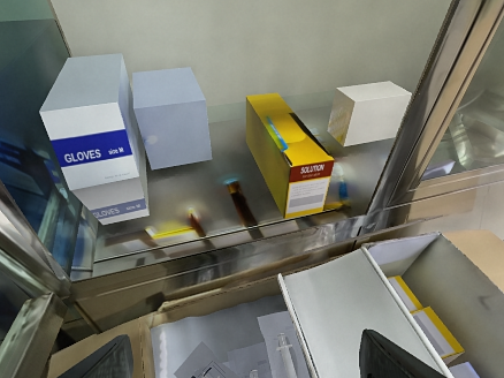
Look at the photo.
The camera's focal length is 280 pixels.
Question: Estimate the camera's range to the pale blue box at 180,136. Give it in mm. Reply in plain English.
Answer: The distance from the camera to the pale blue box at 180,136 is 428 millimeters.

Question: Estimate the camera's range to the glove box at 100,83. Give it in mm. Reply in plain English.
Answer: The distance from the camera to the glove box at 100,83 is 363 millimeters.

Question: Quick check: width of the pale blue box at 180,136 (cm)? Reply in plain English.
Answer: The pale blue box at 180,136 is roughly 9.9 centimeters across.

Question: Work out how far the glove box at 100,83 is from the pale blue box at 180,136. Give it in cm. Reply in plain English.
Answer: The vector from the glove box at 100,83 to the pale blue box at 180,136 has a length of 12.0 centimeters.

